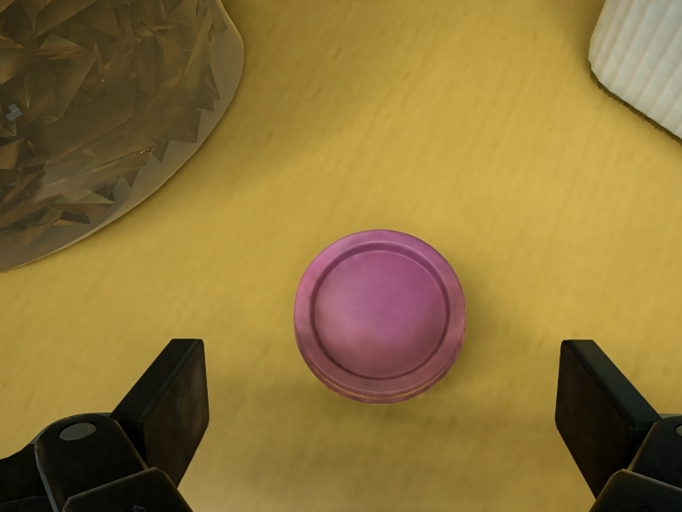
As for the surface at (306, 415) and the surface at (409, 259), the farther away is the surface at (306, 415).
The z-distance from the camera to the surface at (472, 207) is 237mm.
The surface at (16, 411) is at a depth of 220mm.
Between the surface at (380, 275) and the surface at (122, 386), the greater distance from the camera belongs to the surface at (122, 386).
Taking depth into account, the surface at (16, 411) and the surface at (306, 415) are 102mm apart.
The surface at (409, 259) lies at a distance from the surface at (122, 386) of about 116mm.
